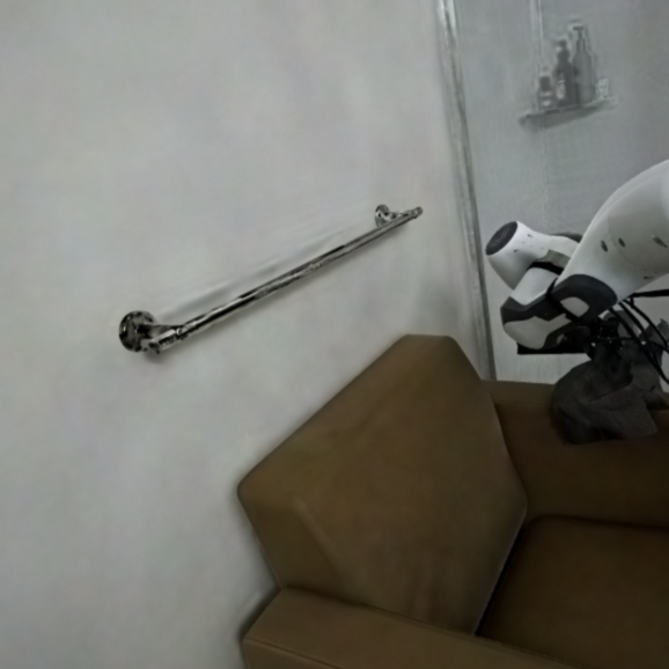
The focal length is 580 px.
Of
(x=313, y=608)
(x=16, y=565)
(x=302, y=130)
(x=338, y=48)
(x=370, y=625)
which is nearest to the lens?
(x=16, y=565)

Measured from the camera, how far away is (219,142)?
2.632 feet

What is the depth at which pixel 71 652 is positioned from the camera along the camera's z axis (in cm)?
65.6

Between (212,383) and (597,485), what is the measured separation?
81.9 cm

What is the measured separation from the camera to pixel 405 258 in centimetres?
125.6

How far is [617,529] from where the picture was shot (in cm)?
115.1

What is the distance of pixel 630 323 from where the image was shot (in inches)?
42.44

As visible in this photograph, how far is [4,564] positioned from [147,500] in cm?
16.5

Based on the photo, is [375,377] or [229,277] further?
[375,377]

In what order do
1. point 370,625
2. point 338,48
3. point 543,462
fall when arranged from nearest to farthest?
1. point 370,625
2. point 338,48
3. point 543,462

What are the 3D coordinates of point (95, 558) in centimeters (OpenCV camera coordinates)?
(-26.4, 24.8, 67.5)

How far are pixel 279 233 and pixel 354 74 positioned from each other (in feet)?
1.255

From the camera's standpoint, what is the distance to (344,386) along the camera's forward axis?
1.074 metres

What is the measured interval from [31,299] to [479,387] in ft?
2.742

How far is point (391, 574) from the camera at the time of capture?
32.48 inches

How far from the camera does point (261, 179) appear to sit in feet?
2.863

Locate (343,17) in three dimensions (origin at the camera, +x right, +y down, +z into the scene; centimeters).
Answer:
(1.6, -57.0, 103.4)

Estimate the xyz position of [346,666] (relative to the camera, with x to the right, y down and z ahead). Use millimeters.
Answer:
(16, 392, 703)

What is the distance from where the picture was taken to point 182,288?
760mm

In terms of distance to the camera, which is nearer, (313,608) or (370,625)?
(370,625)

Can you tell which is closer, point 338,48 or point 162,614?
point 162,614

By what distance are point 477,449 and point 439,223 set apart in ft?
1.900

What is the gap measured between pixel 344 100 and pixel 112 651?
2.957 ft
